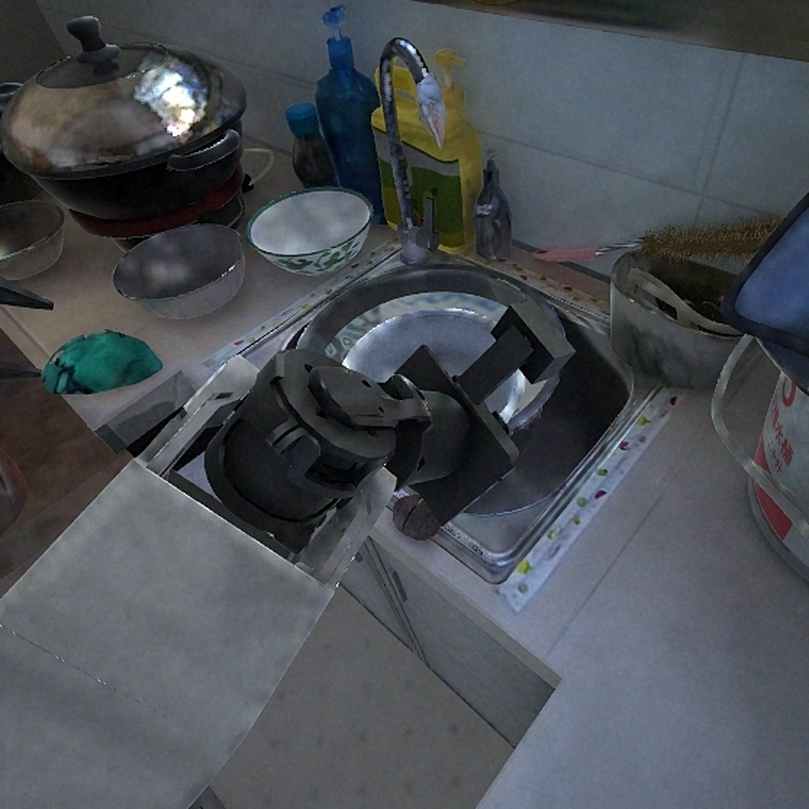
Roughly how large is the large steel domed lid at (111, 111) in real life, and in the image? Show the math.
Real span ≈ 25.4 cm
Edge pixels: (24, 83), (207, 143)
Apparent span = √((207 − 24)² + (143 − 83)²) = 193 px
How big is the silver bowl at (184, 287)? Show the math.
Real span ≈ 17.9 cm
Edge pixels: (113, 271), (244, 271)
Apparent span = 244 − 113 = 131 px
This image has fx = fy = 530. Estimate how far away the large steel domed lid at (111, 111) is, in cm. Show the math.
Distance from the camera = focal length × real span / apparent span = 530 × 25.4 / 193 = 69.8 cm
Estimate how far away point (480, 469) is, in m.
0.331
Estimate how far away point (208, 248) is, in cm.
81.9
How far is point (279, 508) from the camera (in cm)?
22.3
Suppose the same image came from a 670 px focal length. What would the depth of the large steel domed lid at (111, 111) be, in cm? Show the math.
Distance from the camera = focal length × real span / apparent span = 670 × 25.4 / 193 = 88.2 cm
